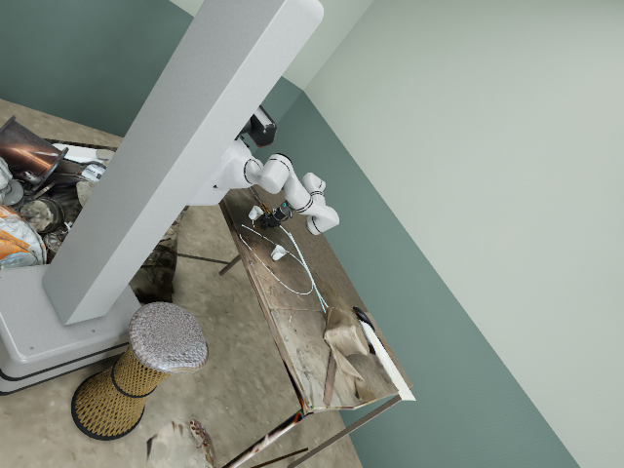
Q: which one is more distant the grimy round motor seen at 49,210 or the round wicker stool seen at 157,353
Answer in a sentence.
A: It's the grimy round motor.
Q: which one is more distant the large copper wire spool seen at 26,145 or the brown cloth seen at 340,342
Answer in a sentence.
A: It's the large copper wire spool.
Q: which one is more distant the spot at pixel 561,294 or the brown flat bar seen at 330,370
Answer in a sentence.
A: It's the spot at pixel 561,294.
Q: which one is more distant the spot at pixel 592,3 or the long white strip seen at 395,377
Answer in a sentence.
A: It's the spot at pixel 592,3.
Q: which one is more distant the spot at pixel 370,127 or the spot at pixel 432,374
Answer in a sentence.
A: It's the spot at pixel 370,127.
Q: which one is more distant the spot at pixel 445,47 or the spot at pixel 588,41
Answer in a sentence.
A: It's the spot at pixel 445,47.
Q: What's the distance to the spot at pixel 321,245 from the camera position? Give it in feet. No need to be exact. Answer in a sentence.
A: The depth is 7 feet.
